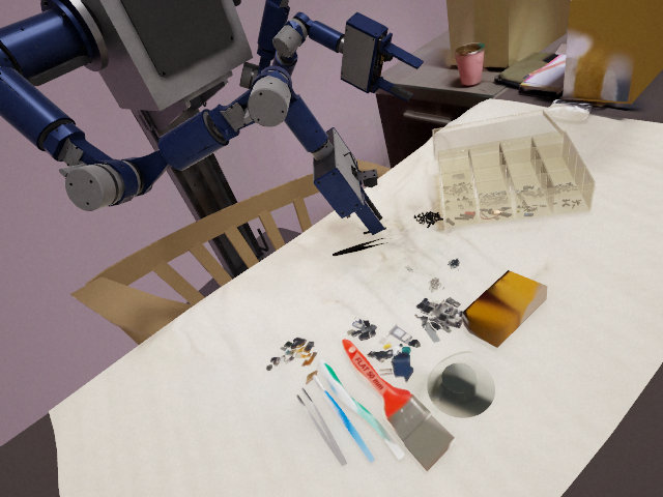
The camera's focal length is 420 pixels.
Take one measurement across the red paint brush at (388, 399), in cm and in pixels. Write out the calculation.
Real span ≈ 17.7 cm
Edges: (347, 356), (442, 456)
Span in the image = √((442 − 347)² + (456 − 356)²) = 138 px
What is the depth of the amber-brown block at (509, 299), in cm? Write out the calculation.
Real span ≈ 11.3 cm
Edges: (474, 335), (530, 279)
Span in the image = √((530 − 474)² + (335 − 279)²) = 79 px
Depth = focal length × real span ÷ span in the image = 420 × 11.3 ÷ 79 = 60.1 cm
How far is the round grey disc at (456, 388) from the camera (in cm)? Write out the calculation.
Real span ≈ 8.1 cm
Edges: (426, 388), (494, 388)
Span in the image = 494 − 426 = 68 px
Depth = focal length × real span ÷ span in the image = 420 × 8.1 ÷ 68 = 50.0 cm
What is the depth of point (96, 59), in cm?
79.7
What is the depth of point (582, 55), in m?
0.883
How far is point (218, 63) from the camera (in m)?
0.933
